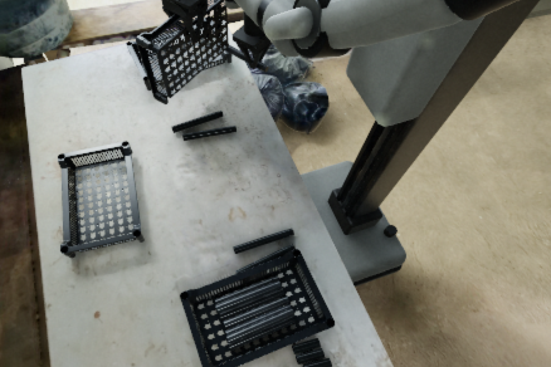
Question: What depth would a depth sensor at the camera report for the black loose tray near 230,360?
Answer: Depth: 62 cm.

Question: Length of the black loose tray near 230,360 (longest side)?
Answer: I'd guess 26 cm.

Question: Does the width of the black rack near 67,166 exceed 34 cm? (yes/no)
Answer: no

